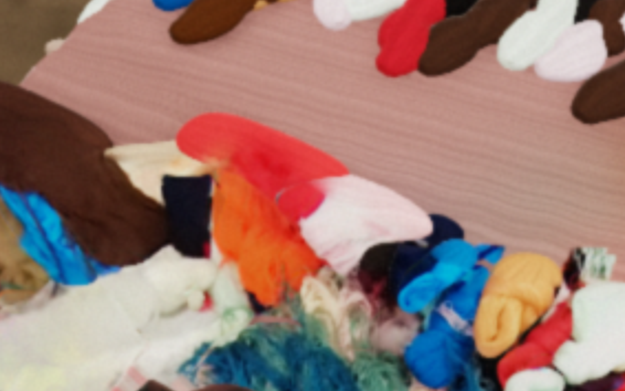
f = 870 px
Q: What's the distance to the white yarn at (179, 294) from the camera position, in m?
A: I'd say 1.36 m.
Q: Find the distance between the coral-red yarn skein at (266, 171) and the camera. In m, please.
A: I'd say 1.26 m.
Q: The point at (162, 237) is how far from the camera, in m?
A: Looks like 1.38 m.
Q: distance camera the point at (334, 316)
In m, please.
A: 1.26 m, roughly.
Q: Tell me how far into the scene the point at (498, 283) sits, measured from the camera. In m, please.
A: The depth is 1.11 m.
Q: The point at (175, 239) and the point at (546, 299): which one is nearer to the camera?
A: the point at (546, 299)
Q: So how far away from us is the point at (343, 301) in this picture, in m?
A: I'd estimate 1.27 m.
